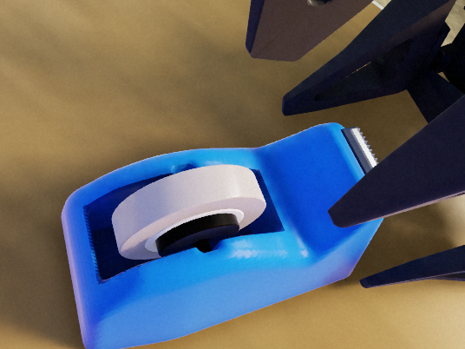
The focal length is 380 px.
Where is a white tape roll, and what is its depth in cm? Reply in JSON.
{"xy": [138, 232], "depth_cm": 9.7}
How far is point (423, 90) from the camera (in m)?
0.20
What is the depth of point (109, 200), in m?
0.11
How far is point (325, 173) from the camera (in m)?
0.13
